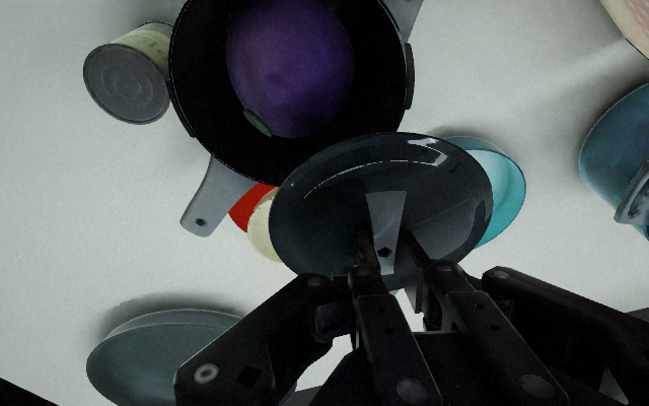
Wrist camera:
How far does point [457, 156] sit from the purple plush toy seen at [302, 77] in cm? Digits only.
8.3

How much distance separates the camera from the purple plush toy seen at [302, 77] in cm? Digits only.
17.1

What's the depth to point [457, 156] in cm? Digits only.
14.6

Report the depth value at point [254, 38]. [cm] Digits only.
16.4

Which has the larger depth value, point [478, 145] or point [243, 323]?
point [478, 145]

